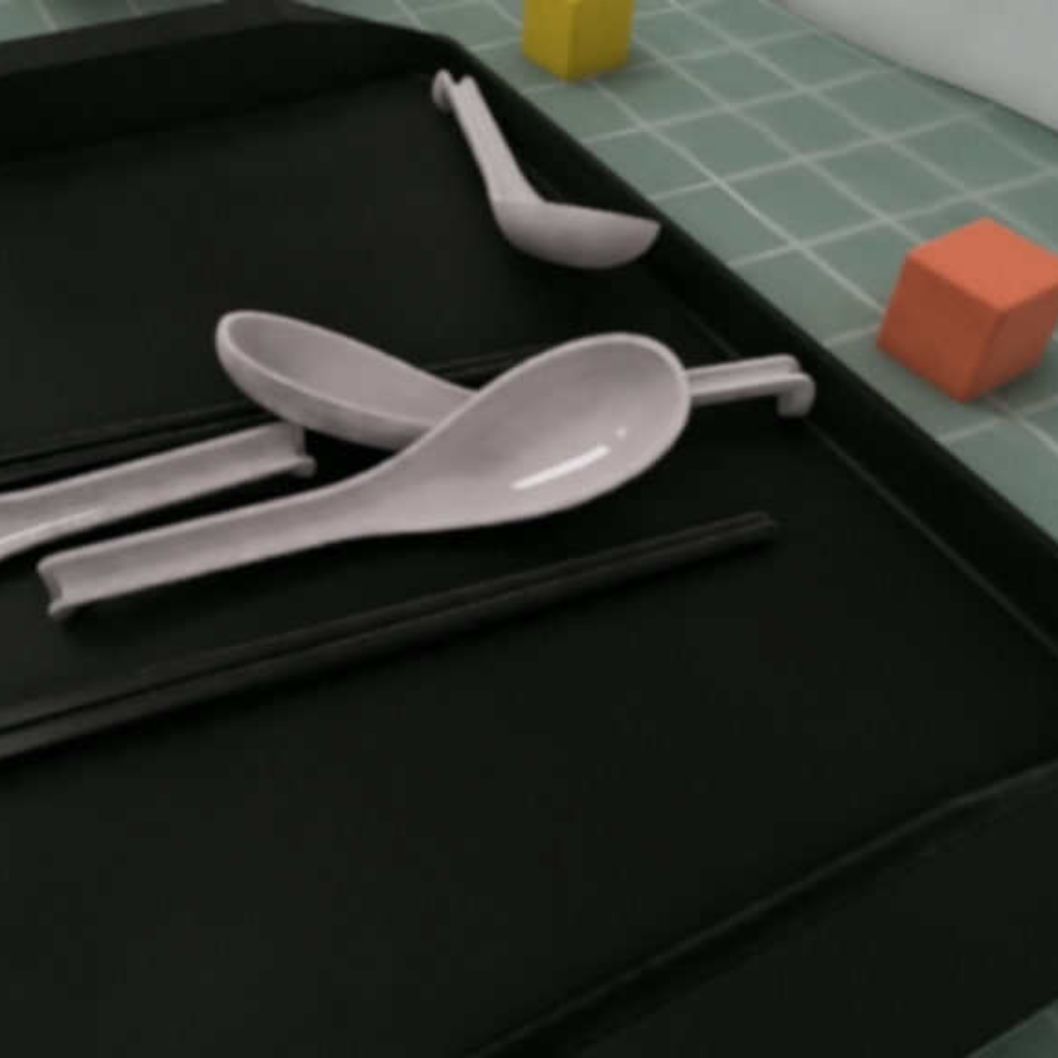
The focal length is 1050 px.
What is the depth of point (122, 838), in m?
0.205
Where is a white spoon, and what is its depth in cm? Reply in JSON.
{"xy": [487, 469], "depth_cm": 26.8}
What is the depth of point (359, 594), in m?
0.247
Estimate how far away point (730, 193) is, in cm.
37.4
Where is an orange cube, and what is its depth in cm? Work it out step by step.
Pixel: (950, 320)
Opposite edges: (931, 384), (1012, 233)
Size in pixels = √((1012 − 931)² + (384 − 233)²) = 171 px
Physical size ≈ 4.6 cm
Depth = focal length × physical size ÷ size in pixels = 1050 × 4.6 ÷ 171 = 28.2 cm
